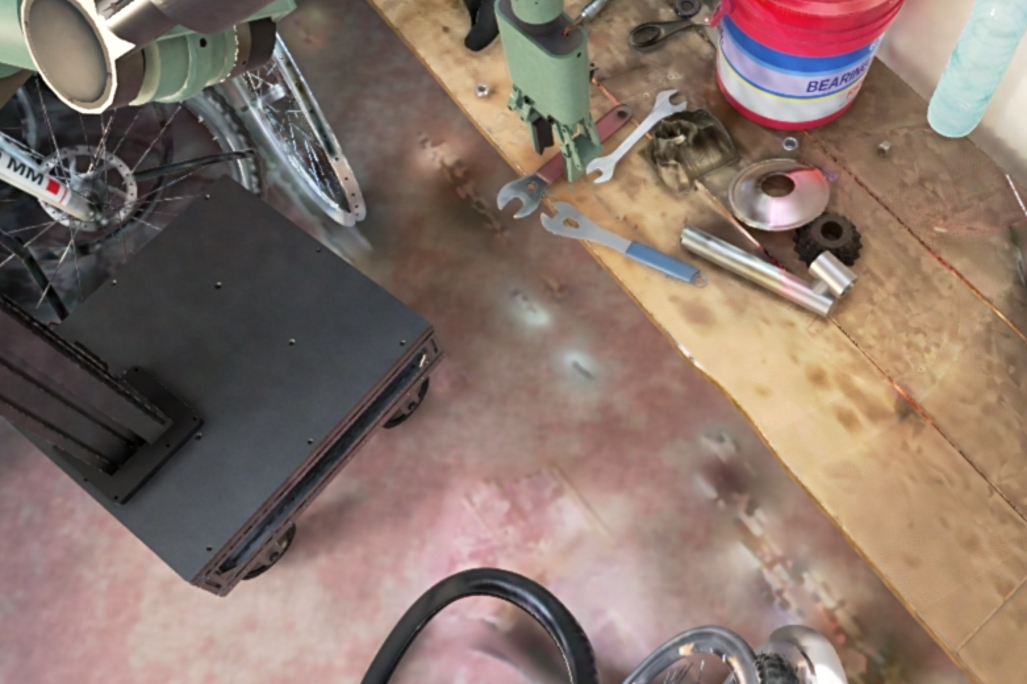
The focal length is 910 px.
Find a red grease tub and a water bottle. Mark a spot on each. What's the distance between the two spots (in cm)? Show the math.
Red grease tub: pixel (773, 58), depth: about 94.1 cm
Water bottle: pixel (1000, 9), depth: about 87.1 cm
Offset in the image plane: about 20.5 cm
Depth offset = 94.1 - 87.1 = 7.0 cm
Total distance = sqrt(offset in the image plane^2 + depth offset^2) = sqrt(20.5^2 + 7.0^2) = 21.7 cm
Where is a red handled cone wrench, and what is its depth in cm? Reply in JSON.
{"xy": [542, 179], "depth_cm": 102.3}
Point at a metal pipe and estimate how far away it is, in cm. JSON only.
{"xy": [748, 266], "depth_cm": 95.5}
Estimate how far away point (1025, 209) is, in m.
1.00
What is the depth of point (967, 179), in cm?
101.7
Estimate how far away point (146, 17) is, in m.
0.55
